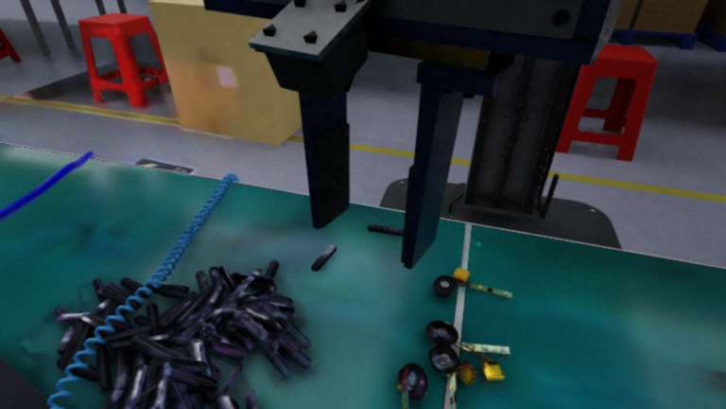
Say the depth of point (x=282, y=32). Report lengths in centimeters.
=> Close to 12.2 cm.
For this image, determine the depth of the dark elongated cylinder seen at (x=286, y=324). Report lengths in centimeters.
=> It's 21.9 cm away.
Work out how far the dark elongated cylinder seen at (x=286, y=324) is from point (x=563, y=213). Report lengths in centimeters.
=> That's roughly 87.7 cm.
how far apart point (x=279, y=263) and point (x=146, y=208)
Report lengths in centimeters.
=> I'd say 13.5 cm.
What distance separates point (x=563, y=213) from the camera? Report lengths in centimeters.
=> Approximately 93.4 cm.
